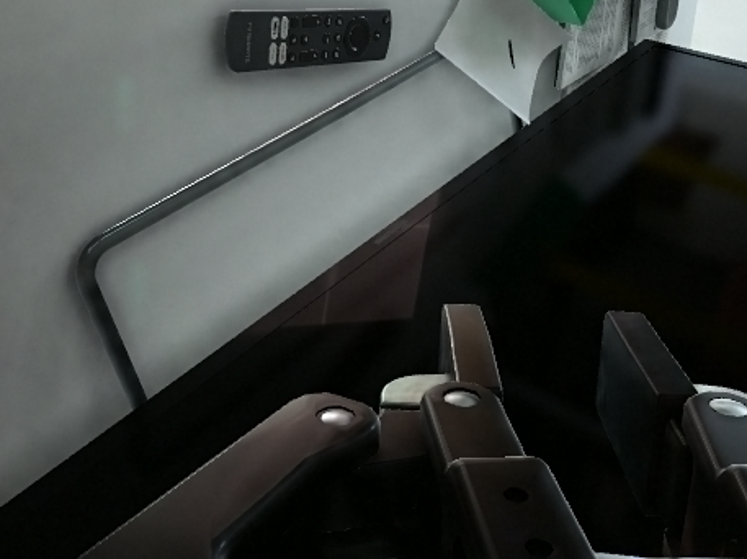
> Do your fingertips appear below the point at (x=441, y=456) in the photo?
No
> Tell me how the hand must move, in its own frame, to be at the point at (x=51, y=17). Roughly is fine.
Left 21 cm; up 5 cm; forward 29 cm
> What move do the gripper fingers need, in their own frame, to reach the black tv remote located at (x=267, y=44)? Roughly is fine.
Left 11 cm; up 3 cm; forward 39 cm
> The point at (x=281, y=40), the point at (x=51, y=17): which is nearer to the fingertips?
The point at (x=51, y=17)
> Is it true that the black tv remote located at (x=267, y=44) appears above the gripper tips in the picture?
Yes
